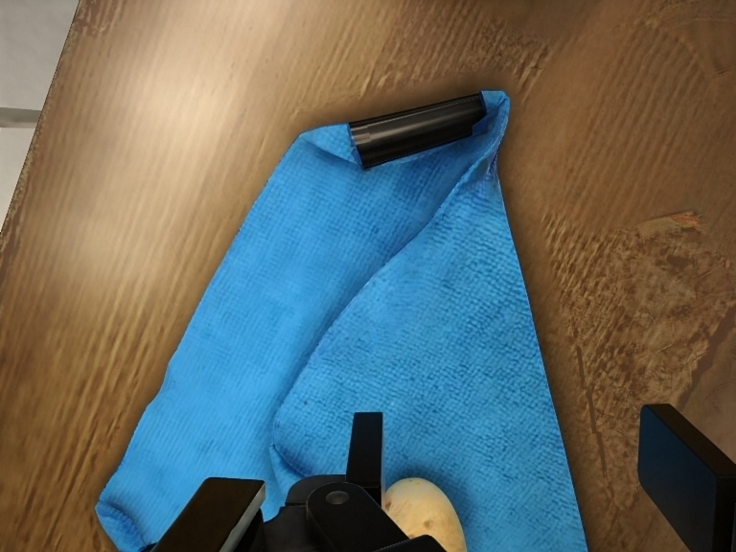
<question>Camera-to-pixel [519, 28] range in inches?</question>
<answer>9.4in</answer>
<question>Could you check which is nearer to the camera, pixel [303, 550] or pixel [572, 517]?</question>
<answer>pixel [303, 550]</answer>
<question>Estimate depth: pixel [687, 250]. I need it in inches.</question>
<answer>10.1in</answer>
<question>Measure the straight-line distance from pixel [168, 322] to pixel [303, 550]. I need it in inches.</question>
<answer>6.7in</answer>
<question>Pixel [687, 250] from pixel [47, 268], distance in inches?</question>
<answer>10.0in</answer>
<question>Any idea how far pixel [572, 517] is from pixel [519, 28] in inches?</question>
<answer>7.6in</answer>
